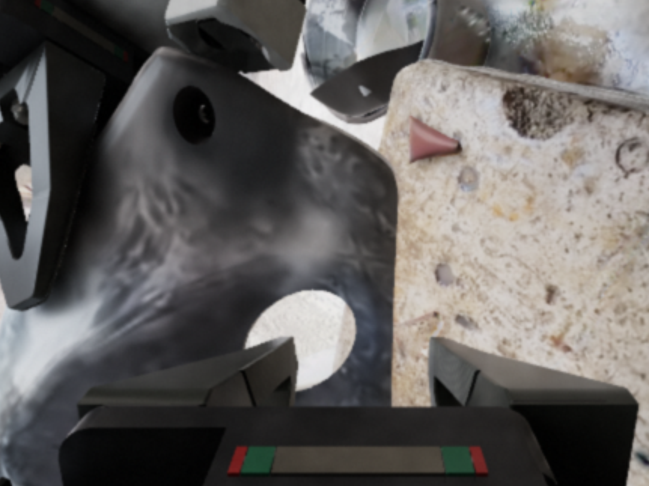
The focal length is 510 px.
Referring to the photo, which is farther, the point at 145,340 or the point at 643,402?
the point at 643,402

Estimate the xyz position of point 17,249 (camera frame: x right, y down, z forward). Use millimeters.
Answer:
(-100, 2, 178)

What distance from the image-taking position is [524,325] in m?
0.411

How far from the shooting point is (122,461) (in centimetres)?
8.0

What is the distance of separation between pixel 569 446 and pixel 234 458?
2.06 inches

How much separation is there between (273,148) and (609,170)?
0.923 ft

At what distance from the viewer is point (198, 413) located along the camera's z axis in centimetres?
8.1

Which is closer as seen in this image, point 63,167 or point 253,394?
point 253,394

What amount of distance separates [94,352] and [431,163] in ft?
1.196

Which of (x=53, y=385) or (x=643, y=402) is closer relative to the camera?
(x=53, y=385)

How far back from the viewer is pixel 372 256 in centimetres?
17.2

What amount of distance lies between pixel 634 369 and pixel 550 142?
0.173m

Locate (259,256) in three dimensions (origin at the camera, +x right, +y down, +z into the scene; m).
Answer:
(-0.020, 0.004, 0.169)

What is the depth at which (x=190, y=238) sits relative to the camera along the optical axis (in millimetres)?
171

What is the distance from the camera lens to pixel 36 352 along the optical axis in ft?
0.565

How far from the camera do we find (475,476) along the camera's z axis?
2.56 inches

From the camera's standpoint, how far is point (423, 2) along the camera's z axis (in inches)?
31.13
